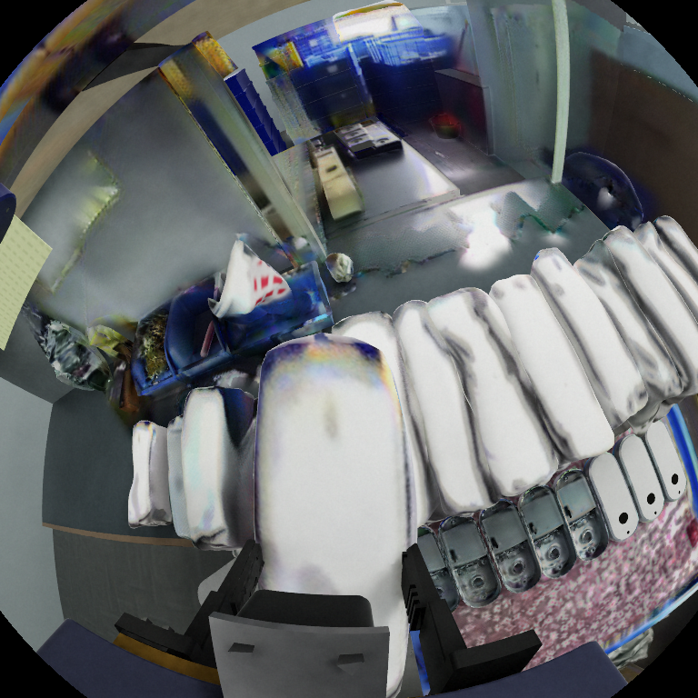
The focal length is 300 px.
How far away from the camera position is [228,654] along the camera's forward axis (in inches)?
1.04

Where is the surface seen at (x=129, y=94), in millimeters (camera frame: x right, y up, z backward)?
(-306, 355, -227)

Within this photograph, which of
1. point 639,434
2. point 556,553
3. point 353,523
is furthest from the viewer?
point 556,553

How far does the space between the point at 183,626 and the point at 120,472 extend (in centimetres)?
125.1

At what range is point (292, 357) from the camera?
121 mm

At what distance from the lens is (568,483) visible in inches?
14.40

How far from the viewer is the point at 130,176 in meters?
0.336

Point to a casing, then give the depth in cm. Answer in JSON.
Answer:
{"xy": [462, 561], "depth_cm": 37.1}

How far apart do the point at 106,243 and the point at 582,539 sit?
0.996 meters

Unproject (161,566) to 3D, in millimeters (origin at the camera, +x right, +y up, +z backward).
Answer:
(-1007, -1168, -1089)

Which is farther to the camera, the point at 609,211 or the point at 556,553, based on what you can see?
the point at 609,211

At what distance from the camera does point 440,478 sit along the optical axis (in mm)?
217

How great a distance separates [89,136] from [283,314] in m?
0.474

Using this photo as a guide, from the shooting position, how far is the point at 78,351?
55.8cm

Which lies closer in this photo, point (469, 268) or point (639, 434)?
point (639, 434)

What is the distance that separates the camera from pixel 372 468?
11.3 cm

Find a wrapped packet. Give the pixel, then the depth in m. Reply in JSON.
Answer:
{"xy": [564, 407], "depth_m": 0.200}

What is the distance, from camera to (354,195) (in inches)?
23.75

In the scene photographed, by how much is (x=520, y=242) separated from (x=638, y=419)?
36.9 centimetres
